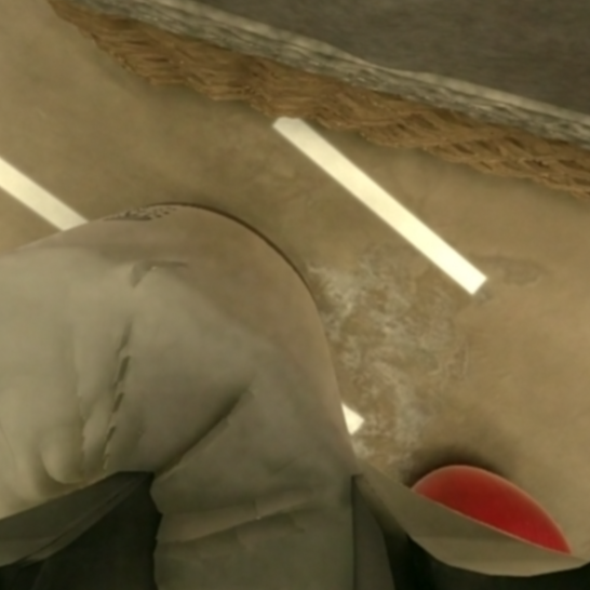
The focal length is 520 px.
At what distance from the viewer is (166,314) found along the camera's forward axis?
0.288ft

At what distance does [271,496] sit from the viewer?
0.330ft

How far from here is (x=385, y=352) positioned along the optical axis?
0.257 meters

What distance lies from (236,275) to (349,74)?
0.048 metres

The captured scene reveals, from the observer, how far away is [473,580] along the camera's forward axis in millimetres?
42

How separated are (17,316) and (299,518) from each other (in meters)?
0.063

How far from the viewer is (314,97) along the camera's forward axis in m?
0.161

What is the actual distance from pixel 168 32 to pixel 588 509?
31.7cm

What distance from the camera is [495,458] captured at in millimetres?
279

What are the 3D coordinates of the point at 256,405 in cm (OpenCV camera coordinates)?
(-0.7, 2.0, 9.3)

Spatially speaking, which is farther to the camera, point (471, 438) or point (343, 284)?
point (471, 438)

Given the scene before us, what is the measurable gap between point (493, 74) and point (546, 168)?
4.90 inches

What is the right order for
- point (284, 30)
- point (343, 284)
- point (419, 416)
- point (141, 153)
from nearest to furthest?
1. point (284, 30)
2. point (141, 153)
3. point (343, 284)
4. point (419, 416)

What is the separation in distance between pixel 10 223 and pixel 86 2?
0.162m

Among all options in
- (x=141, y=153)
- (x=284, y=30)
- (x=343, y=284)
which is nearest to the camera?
(x=284, y=30)

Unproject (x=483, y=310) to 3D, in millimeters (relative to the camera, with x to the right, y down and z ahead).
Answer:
(94, 7, 256)

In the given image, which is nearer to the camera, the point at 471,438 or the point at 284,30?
the point at 284,30

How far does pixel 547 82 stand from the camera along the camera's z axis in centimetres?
8.0

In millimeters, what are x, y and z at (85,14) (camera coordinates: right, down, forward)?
(-46, -62, 111)

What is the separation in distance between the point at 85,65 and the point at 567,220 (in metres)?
0.230

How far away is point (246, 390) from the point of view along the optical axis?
9.3cm

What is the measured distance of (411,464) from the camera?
275mm

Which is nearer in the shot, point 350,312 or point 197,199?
point 197,199
